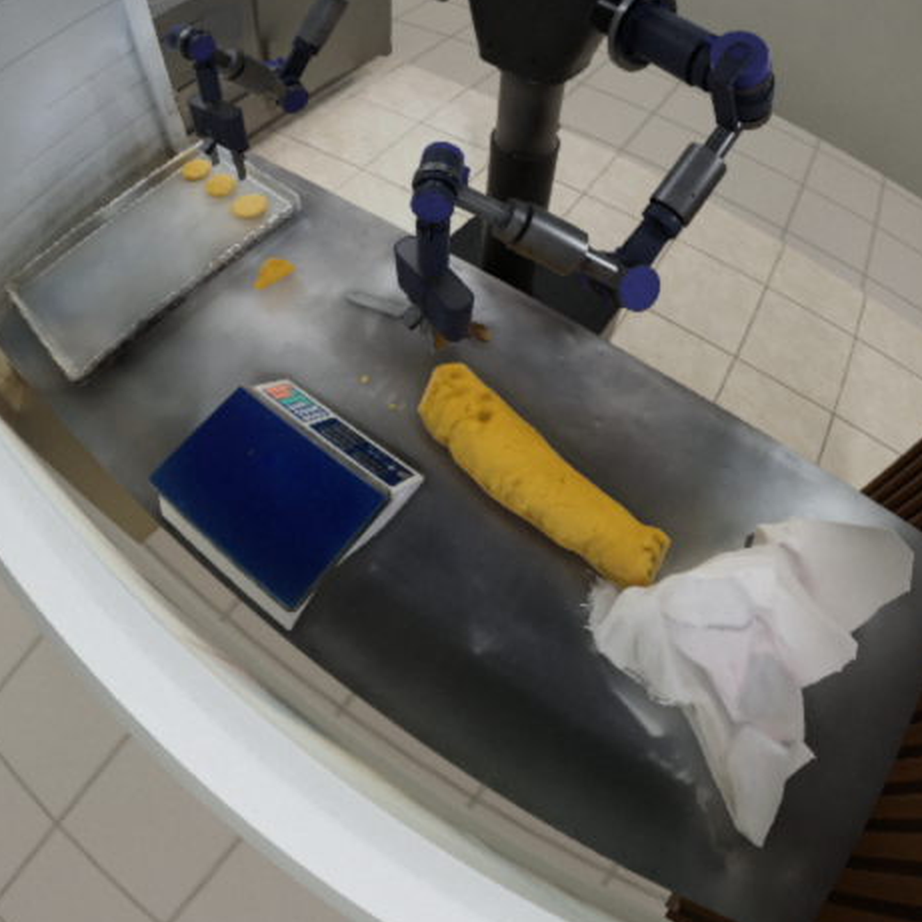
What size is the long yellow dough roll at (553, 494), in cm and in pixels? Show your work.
Physical span ~ 49.2 cm
Edge pixels: (426, 387), (653, 578)
Span in the image = sqrt((653 - 426)**2 + (578 - 387)**2) = 297 px
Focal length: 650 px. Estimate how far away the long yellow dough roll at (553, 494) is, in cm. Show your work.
Distance from the camera = focal length * physical span / span in the image = 650 * 49.2 / 297 = 107.7 cm
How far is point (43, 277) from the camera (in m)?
1.260
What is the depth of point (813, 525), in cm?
101.1
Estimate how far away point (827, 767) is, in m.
0.807
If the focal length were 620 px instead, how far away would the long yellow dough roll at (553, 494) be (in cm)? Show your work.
Distance from the camera = focal length * physical span / span in the image = 620 * 49.2 / 297 = 102.7 cm
